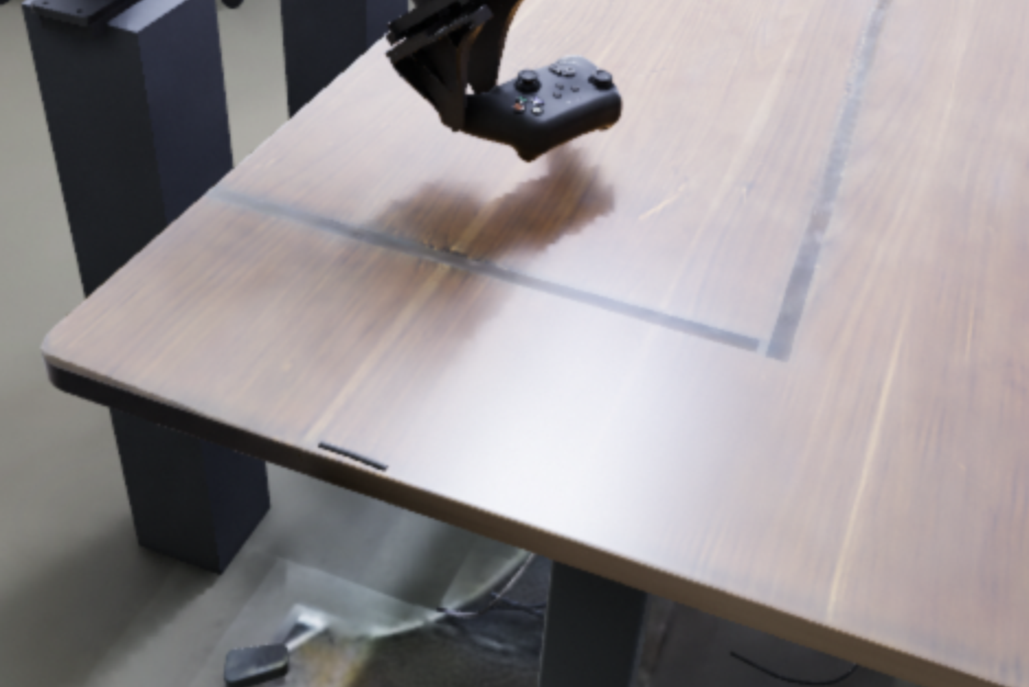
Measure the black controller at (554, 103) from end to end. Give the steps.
True size ≈ 12.6 cm
Opposite edges: (476, 137), (611, 79)
Apparent size = √((611 − 476)² + (137 − 79)²) = 147 px
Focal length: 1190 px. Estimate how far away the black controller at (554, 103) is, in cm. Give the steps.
Depth = focal length × true size ÷ apparent size = 1190 × 12.6 ÷ 147 = 102.0 cm
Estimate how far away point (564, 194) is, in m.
1.03
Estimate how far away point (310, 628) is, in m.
1.68
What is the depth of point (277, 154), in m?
1.04
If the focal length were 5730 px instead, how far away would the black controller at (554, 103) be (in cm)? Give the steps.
Depth = focal length × true size ÷ apparent size = 5730 × 12.6 ÷ 147 = 491.1 cm
